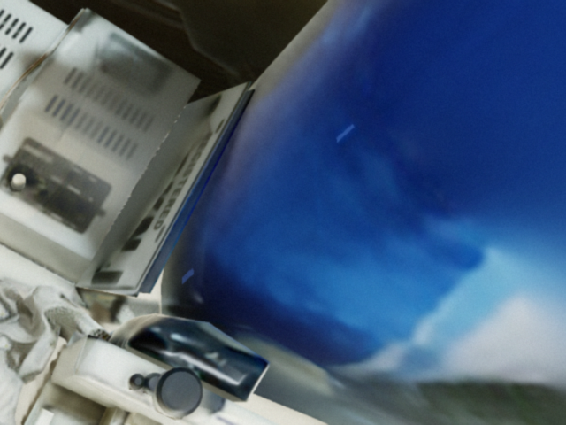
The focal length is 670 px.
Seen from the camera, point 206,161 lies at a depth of 0.595 m.
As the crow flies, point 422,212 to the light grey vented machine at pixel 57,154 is 0.321 m.
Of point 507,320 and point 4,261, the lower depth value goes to point 507,320.
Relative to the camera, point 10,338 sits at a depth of 0.585 m.
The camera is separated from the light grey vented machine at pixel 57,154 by 0.572 m.
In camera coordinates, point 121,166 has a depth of 0.585 m.
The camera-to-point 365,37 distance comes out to 0.408 m.
